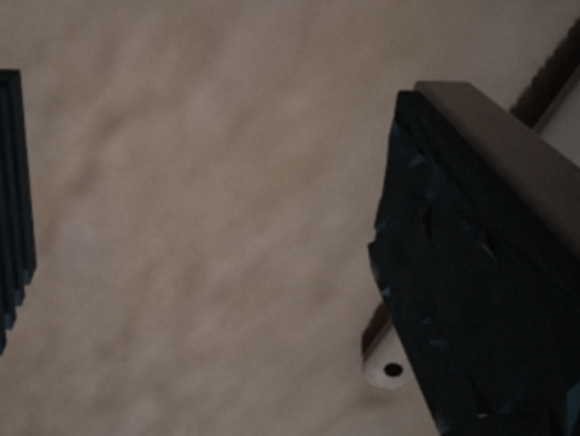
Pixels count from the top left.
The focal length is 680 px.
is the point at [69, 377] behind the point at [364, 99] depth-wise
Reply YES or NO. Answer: YES
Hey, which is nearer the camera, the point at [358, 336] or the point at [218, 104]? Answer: point at [218, 104]
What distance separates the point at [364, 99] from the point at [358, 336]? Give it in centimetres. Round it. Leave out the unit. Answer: 6
